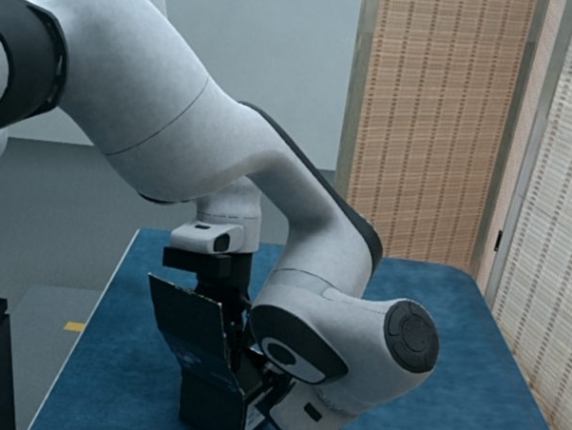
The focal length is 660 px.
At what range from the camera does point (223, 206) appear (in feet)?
2.809

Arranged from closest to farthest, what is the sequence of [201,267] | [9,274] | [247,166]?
[247,166] → [201,267] → [9,274]

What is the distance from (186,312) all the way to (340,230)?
20.6 cm

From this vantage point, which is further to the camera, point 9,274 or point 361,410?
point 9,274

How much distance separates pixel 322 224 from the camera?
0.683 meters

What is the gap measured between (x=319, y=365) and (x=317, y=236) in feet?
0.430

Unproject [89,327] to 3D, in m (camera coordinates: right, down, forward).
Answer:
(-0.327, 0.188, 1.091)

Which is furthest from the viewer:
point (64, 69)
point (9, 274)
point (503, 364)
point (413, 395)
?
point (9, 274)

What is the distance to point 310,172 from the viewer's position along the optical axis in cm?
65.6

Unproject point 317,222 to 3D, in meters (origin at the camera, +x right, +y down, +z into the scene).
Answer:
(0.032, 0.007, 0.685)

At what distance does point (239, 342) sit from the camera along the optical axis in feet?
2.893

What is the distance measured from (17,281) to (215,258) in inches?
80.21

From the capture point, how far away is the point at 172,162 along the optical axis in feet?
1.676

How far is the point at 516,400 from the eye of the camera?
105.4 cm

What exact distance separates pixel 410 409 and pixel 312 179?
0.501 metres

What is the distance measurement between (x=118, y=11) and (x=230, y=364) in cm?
55.1

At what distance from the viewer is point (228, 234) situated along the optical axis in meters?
0.842

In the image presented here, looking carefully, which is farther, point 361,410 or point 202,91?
point 361,410

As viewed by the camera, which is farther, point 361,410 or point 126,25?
point 361,410

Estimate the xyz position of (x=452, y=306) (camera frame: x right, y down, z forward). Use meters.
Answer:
(0.326, 0.180, 1.316)

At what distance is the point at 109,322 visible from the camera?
3.655 ft

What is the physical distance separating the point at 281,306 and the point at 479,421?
20.37 inches

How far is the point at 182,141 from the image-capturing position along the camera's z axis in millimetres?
506
